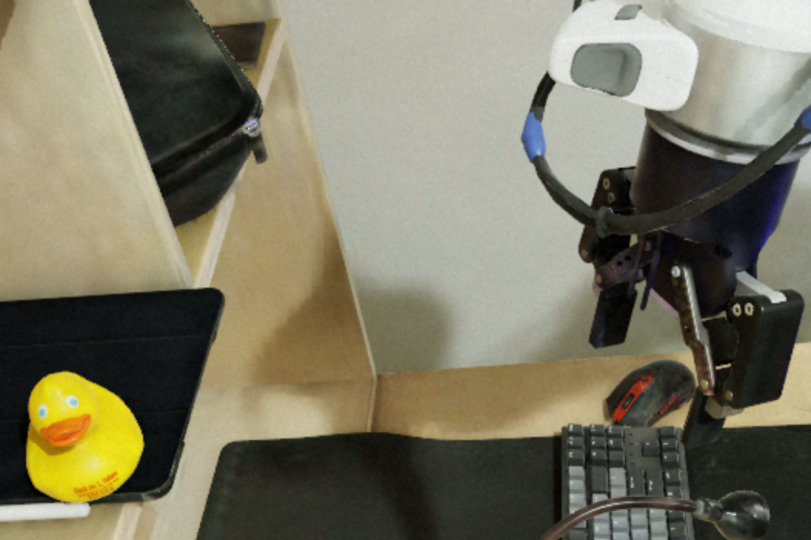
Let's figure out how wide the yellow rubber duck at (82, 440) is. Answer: 64 mm
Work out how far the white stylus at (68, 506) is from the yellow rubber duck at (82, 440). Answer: 44 mm
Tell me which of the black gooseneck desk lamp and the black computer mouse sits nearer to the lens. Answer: The black gooseneck desk lamp
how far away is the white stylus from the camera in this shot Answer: 615 mm
